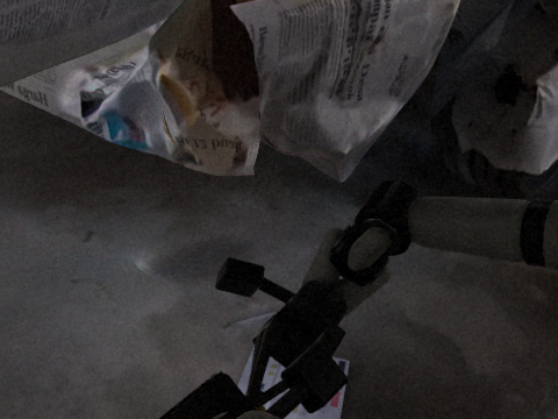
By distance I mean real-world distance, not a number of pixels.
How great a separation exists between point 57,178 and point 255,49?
1.062 meters

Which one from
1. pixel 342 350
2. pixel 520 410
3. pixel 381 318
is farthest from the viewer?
pixel 381 318

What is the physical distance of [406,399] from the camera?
1017mm

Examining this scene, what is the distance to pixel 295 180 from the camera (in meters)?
1.521

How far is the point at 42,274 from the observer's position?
1.195 metres

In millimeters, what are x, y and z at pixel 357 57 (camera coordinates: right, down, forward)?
(60, -115, 564)

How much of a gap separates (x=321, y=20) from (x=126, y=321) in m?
0.720

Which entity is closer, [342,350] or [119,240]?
[342,350]

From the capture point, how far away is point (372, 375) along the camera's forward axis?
105.3 centimetres

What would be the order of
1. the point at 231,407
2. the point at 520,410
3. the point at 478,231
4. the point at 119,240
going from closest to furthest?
the point at 231,407 < the point at 478,231 < the point at 520,410 < the point at 119,240

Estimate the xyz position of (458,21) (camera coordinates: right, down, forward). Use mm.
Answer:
(285, -298, 1171)

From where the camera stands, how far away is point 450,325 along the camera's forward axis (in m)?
1.161

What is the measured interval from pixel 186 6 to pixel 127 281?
2.377 ft

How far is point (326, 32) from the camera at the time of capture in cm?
51.6

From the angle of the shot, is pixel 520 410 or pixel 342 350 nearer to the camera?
pixel 520 410

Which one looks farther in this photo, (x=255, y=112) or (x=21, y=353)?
(x=21, y=353)

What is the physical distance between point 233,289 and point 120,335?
0.356 metres

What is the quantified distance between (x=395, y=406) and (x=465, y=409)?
9.7 cm

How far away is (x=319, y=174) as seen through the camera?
155.5 centimetres

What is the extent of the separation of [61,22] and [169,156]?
189 mm

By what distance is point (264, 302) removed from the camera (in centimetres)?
117.7

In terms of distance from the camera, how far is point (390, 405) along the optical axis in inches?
39.57

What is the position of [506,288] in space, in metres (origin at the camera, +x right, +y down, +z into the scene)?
(0.389, 0.134, 1.258)
